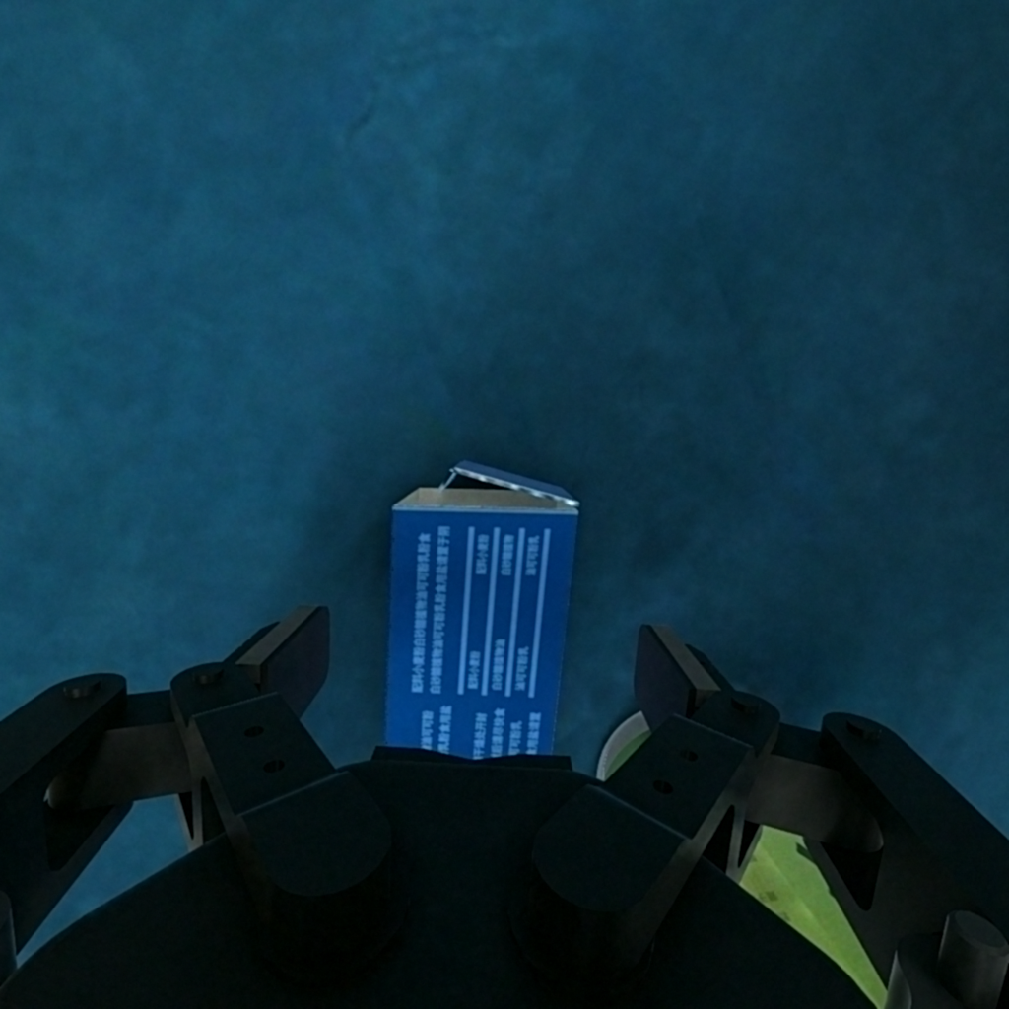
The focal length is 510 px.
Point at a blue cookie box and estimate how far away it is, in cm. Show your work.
Location: (483, 682)
Edges: (389, 600), (566, 620)
Apparent size = √((566 − 389)² + (620 − 600)²) = 178 px
True size ≈ 5.0 cm
Depth = focal length × true size / apparent size = 510 × 5.0 / 178 = 14.3 cm
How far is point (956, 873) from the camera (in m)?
0.06
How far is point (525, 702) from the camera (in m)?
0.15
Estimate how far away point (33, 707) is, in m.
0.08
